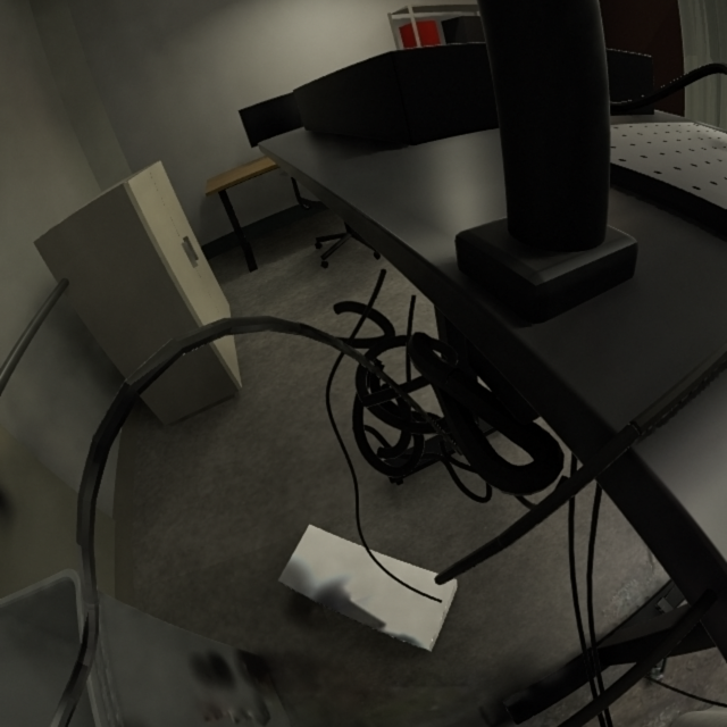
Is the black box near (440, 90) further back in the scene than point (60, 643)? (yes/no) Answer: No
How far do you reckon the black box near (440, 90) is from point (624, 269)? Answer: 278 millimeters
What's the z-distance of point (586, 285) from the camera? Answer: 95 millimeters
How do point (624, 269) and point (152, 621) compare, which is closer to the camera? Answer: Point (624, 269)
